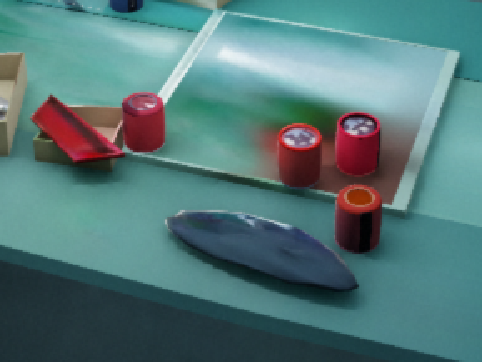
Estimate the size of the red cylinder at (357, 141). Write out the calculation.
Real size ≈ 11.4 cm
Edge pixels: (357, 111), (357, 176)
Size in pixels = 176 - 111 = 65 px
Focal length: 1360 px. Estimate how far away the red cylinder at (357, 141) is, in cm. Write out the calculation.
Depth = focal length · real size / size in pixels = 1360 · 11.4 / 65 = 238.5 cm
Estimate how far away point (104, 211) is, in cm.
232.5
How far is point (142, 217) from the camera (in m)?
2.310
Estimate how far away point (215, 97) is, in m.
2.591
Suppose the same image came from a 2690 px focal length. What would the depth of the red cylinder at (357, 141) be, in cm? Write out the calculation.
Depth = focal length · real size / size in pixels = 2690 · 11.4 / 65 = 471.8 cm
